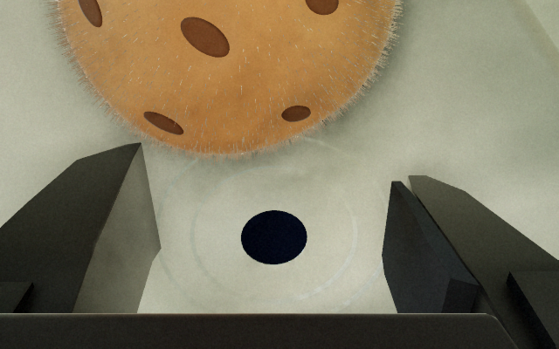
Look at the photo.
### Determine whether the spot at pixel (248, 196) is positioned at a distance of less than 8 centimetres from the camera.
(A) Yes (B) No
B

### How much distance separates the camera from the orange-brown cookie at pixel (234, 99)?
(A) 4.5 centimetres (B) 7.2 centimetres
B

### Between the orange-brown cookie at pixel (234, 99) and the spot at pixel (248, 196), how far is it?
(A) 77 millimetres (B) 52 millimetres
B

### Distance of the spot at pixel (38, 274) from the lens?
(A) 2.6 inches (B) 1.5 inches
A

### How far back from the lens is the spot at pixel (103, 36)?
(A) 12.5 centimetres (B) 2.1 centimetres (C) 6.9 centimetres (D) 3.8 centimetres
C

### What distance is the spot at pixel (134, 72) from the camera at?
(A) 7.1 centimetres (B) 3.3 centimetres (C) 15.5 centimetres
A

